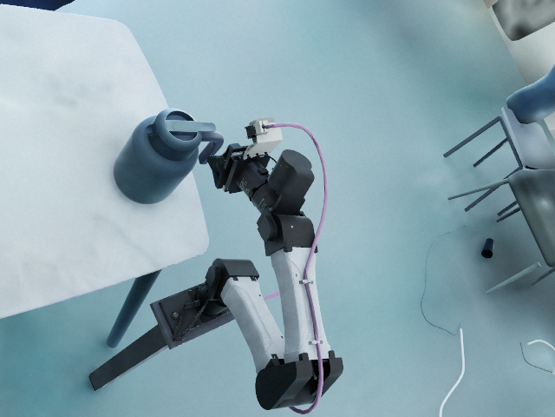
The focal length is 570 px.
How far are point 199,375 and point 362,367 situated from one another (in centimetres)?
73.9

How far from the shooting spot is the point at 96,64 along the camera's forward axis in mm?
1314

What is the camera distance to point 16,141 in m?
1.127

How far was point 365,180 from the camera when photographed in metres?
2.849

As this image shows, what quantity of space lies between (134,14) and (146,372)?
153.3 cm

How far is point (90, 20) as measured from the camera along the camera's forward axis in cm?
136.1

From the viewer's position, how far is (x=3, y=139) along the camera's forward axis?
111.4 cm

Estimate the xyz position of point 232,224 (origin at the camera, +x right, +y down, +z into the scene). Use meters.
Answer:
(-0.179, 0.064, 2.273)

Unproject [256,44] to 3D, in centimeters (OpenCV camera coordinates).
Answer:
(-10.6, -81.9, 283.7)

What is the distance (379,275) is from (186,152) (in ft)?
5.599

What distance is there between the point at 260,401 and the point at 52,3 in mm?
1261

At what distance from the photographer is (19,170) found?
110.3 cm

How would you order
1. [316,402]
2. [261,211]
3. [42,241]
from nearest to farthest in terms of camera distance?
1. [316,402]
2. [261,211]
3. [42,241]

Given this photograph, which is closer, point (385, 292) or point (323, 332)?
point (323, 332)

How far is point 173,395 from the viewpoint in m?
1.843

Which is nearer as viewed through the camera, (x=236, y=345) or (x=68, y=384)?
(x=68, y=384)

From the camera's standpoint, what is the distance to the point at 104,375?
1.618 m
